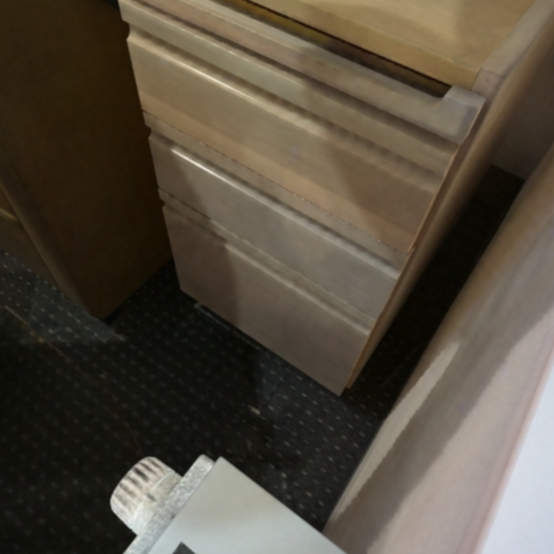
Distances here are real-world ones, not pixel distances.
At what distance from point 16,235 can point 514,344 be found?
0.876m

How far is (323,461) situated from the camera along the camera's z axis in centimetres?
89.2

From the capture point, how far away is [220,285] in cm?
84.4

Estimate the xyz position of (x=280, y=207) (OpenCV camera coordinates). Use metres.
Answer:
(0.005, -0.087, 0.590)

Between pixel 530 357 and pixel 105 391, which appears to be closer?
pixel 530 357

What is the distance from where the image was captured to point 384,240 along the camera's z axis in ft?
1.673

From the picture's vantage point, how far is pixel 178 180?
68.2 centimetres

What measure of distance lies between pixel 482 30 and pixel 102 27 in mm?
459

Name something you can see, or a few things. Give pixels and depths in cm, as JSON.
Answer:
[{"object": "nightstand drawer", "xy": [367, 265], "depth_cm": 55.7}]

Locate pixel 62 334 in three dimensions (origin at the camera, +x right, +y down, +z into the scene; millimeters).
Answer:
(-458, 123, 1014)

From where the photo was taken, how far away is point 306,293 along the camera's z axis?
691 millimetres

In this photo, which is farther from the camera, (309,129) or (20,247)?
(20,247)

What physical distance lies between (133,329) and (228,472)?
0.779 meters

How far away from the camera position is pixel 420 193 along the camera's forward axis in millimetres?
437

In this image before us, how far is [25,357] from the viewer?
98.1 centimetres

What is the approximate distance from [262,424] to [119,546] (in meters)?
0.316

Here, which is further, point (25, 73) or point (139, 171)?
point (139, 171)

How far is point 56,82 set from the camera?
590 mm
